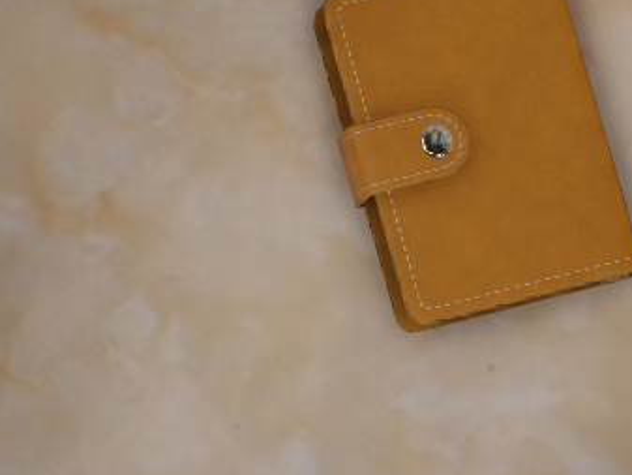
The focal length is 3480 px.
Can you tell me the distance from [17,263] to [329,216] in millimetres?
95

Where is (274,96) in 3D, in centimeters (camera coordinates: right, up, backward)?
(-1.2, 4.2, -104.8)

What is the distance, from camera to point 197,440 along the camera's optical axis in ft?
3.357

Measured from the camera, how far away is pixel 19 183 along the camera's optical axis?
1.028 m

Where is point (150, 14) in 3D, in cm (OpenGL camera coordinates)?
(-4.9, 6.7, -104.5)

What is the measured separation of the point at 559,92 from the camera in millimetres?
1044

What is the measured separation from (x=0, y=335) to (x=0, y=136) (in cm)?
5.9

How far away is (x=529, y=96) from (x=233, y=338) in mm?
115

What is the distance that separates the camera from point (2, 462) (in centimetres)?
101.2

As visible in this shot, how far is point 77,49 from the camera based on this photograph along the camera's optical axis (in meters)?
1.039

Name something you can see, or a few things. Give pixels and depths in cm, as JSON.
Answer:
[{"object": "brown card holder", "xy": [522, 134], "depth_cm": 104.0}]

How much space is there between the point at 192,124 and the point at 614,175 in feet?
0.418

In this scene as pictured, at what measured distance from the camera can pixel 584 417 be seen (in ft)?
3.433

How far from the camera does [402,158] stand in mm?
1028

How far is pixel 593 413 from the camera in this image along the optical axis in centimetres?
104.7
